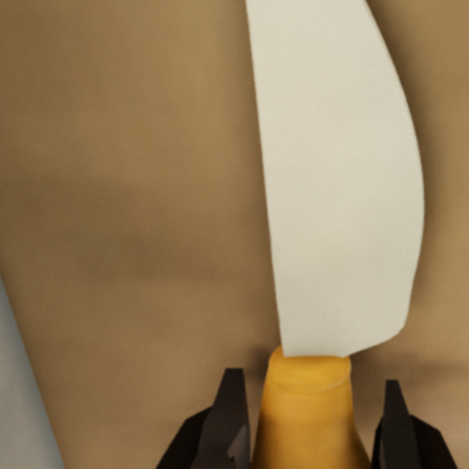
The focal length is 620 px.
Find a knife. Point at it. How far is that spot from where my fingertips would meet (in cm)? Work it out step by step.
Where the fingertips would meet: pixel (310, 407), depth ≈ 12.6 cm
Knife: pixel (353, 255), depth ≈ 9.8 cm
Ahead = object depth - fingertip depth = 9.8 - 12.6 = -2.8 cm
Right of the fingertips ≈ 0.7 cm
Down from the fingertips ≈ -3.4 cm
Straight-line distance = √(ahead² + right² + down²) = √((-2.8)² + 0.7² + (-3.4)²) = 4.5 cm
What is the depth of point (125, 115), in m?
0.11
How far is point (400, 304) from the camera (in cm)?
10.4
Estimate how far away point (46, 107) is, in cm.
10.5
